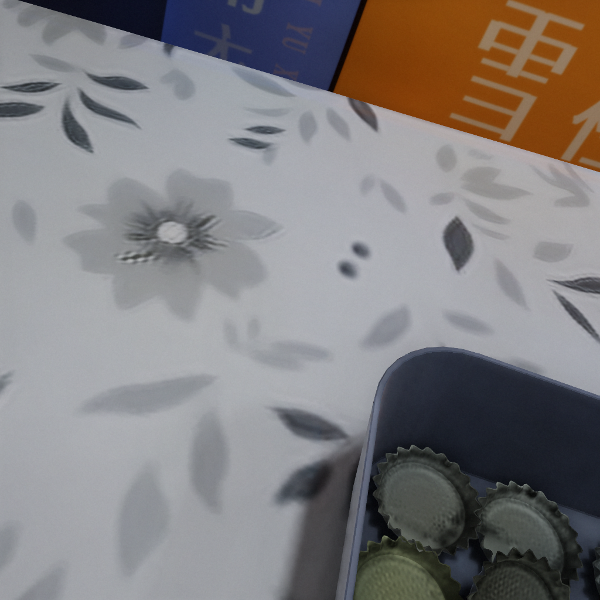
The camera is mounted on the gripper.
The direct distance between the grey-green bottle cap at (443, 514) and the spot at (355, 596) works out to 3.8 centimeters.
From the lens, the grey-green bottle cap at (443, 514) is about 18.4 centimeters away.
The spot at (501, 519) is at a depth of 18.8 centimeters.
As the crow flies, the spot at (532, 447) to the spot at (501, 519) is 2.2 centimeters.
